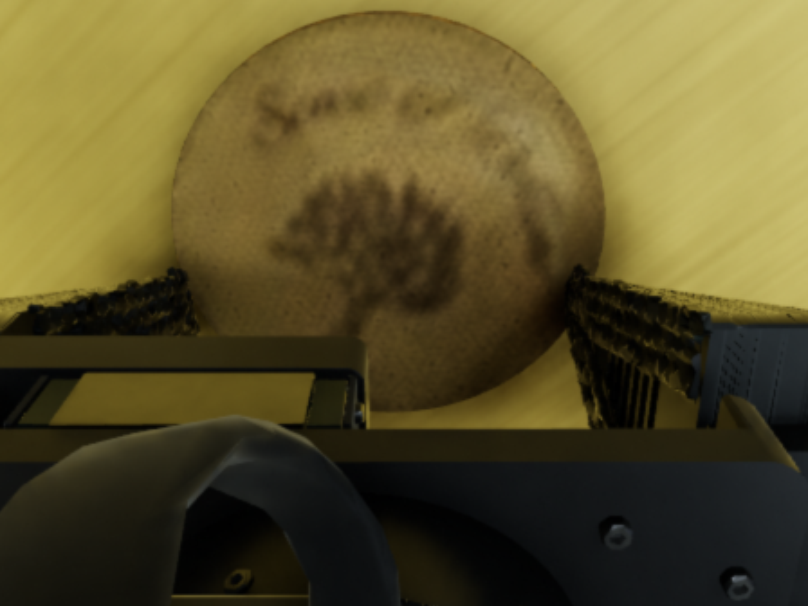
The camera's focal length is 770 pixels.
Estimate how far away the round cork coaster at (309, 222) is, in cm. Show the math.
True size ≈ 9.4 cm
Edge pixels: (202, 109), (564, 290)
Size in the image = √((564 - 202)² + (290 - 109)²) = 405 px
Depth = focal length · true size / size in the image = 770 · 9.4 / 405 = 17.9 cm
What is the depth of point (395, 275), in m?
0.19
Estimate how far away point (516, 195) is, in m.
0.18
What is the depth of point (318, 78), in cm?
16.8
